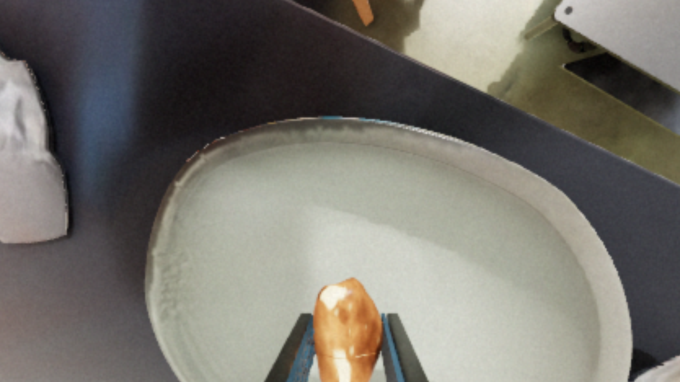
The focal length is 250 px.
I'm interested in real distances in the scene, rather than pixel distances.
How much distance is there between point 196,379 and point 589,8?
720 millimetres

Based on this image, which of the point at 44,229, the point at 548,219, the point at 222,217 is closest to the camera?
the point at 548,219

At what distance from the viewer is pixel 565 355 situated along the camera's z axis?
0.098 metres

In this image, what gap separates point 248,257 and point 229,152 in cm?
7.7

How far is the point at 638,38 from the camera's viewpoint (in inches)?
15.97

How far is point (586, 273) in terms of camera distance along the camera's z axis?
7.8 centimetres

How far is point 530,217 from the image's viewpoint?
8.3cm

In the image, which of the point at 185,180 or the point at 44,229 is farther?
the point at 44,229

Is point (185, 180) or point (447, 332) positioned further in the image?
point (447, 332)

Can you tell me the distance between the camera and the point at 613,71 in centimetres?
53.8

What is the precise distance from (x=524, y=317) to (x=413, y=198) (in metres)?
0.074

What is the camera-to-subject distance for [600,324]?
0.269ft

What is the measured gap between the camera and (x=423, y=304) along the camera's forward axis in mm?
151

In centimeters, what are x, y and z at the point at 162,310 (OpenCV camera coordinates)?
(-9.1, 6.2, 13.6)

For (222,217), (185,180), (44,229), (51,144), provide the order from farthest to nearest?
(44,229), (51,144), (222,217), (185,180)

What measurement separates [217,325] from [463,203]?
155mm

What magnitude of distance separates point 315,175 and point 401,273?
8.1 centimetres

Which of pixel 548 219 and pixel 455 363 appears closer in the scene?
pixel 548 219

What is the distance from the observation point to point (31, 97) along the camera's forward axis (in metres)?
0.179

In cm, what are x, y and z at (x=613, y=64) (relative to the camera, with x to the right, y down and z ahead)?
(62.7, -28.9, 53.5)

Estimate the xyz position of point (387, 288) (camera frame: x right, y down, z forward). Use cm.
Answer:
(3.0, 6.0, 15.4)

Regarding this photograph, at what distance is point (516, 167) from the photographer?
0.074m

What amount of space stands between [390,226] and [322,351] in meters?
0.069
